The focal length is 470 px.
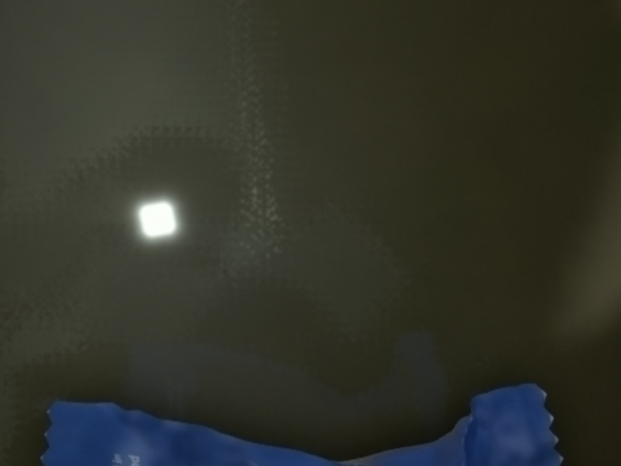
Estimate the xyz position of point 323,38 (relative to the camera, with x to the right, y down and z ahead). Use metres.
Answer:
(0.002, -0.034, 0.084)

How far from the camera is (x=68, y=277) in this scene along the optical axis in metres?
0.078

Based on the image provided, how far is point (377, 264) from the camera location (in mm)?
84

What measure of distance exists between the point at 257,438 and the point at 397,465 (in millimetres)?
24

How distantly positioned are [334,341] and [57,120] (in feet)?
0.201

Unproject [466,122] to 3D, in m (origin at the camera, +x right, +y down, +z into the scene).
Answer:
(0.027, -0.019, 0.086)

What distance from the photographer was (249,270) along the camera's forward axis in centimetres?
8.1

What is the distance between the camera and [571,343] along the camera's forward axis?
0.087 metres

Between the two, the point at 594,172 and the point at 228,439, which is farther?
the point at 594,172

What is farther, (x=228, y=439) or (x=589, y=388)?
(x=589, y=388)

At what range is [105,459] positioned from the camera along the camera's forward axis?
61 mm

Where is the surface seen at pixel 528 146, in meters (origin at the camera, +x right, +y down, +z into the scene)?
(0.038, -0.015, 0.087)

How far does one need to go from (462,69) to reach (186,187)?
5.2cm

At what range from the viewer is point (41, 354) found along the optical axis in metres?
0.077

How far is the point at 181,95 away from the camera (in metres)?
0.081

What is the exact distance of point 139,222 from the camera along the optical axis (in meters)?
0.080

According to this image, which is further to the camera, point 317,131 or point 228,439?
point 317,131

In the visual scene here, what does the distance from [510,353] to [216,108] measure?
0.217ft

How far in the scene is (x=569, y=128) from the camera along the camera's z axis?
88mm

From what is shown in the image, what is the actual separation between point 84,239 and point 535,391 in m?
0.072
